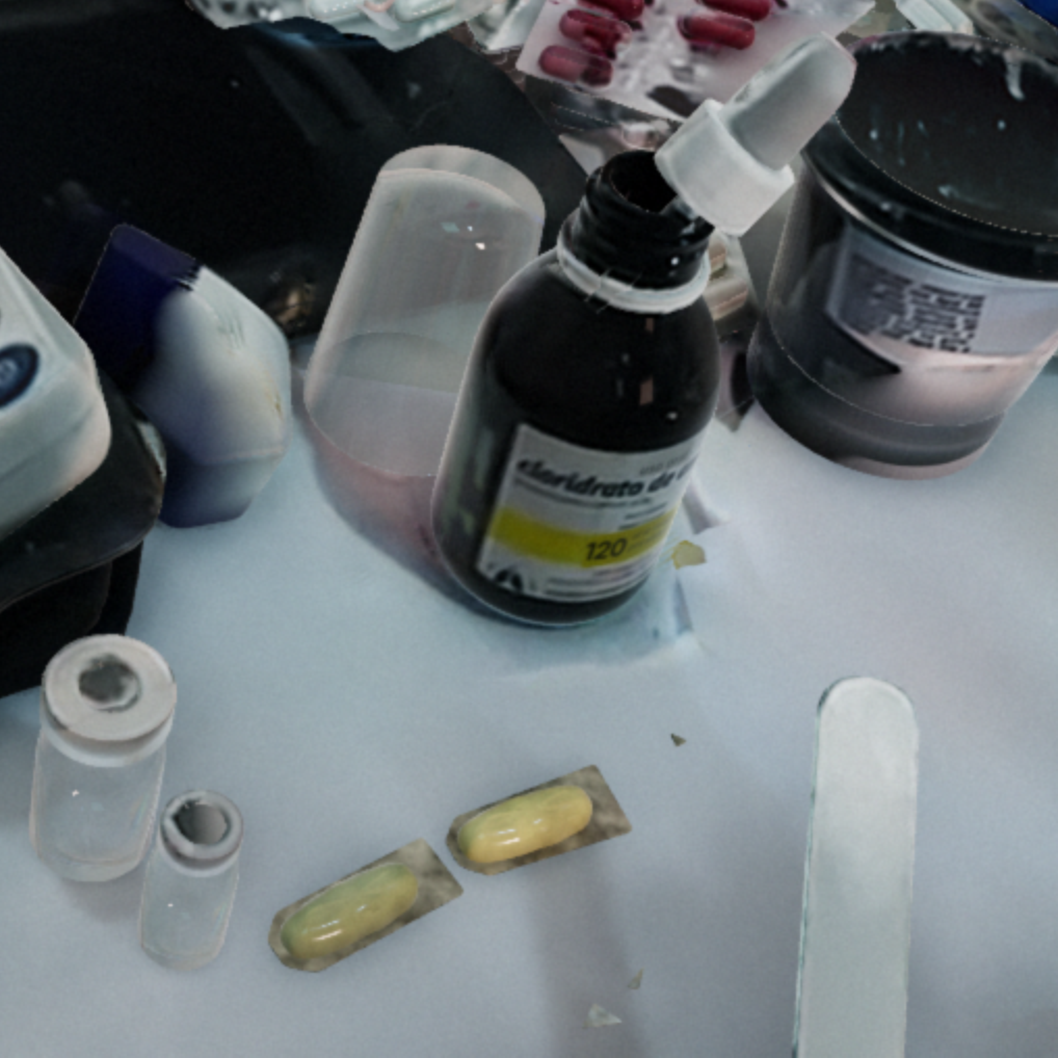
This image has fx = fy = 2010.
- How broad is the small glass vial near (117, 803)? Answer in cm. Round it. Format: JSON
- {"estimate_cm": 2}
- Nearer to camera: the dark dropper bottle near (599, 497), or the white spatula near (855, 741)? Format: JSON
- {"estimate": "white spatula"}
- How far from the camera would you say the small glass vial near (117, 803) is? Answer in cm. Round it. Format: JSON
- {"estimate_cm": 35}
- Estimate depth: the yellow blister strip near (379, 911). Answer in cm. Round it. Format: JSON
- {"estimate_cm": 37}
